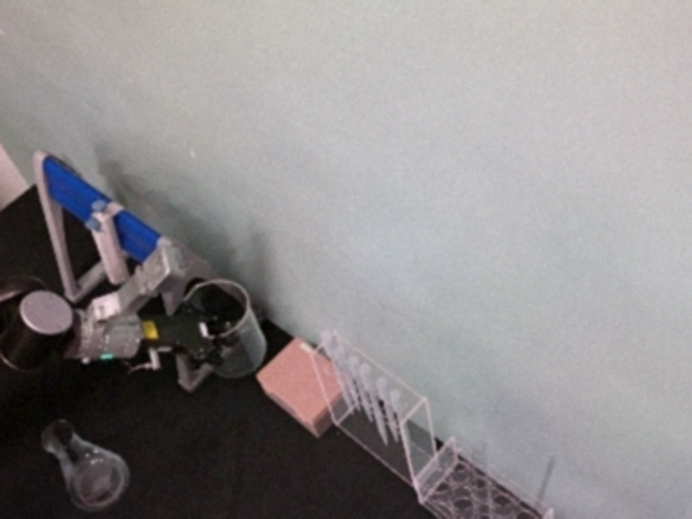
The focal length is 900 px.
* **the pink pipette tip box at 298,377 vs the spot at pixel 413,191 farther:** The pink pipette tip box at 298,377
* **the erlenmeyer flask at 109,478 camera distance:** 1.215 m
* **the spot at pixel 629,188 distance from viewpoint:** 0.579 m
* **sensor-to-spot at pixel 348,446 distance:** 1.237 m
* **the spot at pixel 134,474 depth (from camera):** 1.263 m
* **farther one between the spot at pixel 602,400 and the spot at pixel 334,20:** The spot at pixel 602,400
